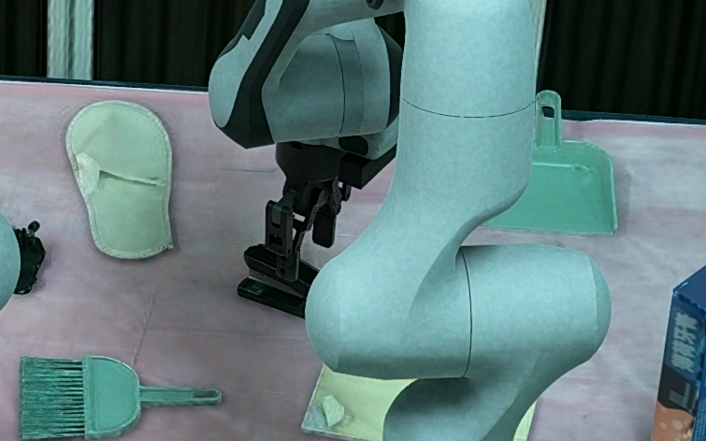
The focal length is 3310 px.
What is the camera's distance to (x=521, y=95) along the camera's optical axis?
2.659 metres

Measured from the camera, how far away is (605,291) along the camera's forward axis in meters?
2.758

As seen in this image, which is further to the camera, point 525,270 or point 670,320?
point 670,320

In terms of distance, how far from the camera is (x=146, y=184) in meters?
3.502

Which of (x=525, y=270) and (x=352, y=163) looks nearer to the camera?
(x=525, y=270)

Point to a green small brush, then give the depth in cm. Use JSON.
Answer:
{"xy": [126, 398], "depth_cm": 320.1}

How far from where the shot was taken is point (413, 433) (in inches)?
110.35

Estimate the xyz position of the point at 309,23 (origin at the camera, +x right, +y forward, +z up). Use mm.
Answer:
(-38, 2914, 174)

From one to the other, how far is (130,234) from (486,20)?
886 mm

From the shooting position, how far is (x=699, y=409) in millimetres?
3102

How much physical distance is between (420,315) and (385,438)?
0.168 meters

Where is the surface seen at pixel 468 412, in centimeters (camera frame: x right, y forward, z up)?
(9.8, 278.5, -16.2)

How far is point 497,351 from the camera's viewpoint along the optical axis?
2731 mm

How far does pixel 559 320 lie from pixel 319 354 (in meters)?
0.201

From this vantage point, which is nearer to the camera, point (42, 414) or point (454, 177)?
point (454, 177)

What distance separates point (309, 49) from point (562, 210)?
0.555 metres

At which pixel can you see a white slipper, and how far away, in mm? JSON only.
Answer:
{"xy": [135, 162], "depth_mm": 3527}

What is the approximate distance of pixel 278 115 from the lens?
3.029 metres

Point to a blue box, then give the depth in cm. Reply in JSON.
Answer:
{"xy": [692, 316], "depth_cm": 304.8}

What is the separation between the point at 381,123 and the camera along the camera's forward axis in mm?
3070
